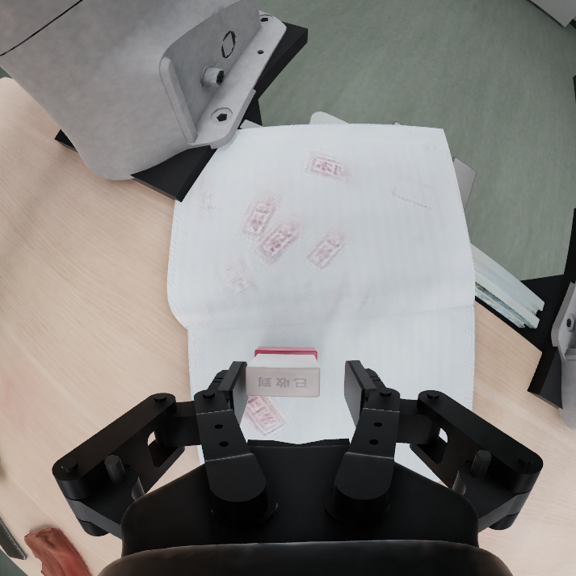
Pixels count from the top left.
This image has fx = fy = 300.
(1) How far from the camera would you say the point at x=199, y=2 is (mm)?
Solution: Roughly 117 mm.
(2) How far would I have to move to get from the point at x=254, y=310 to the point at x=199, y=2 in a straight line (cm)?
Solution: Roughly 20.9 cm.
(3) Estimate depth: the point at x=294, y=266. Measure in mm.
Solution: Roughly 194 mm.
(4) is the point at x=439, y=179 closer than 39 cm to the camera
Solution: Yes.
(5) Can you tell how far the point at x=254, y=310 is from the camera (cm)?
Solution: Roughly 19.2 cm.
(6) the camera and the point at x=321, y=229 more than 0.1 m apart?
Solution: Yes.
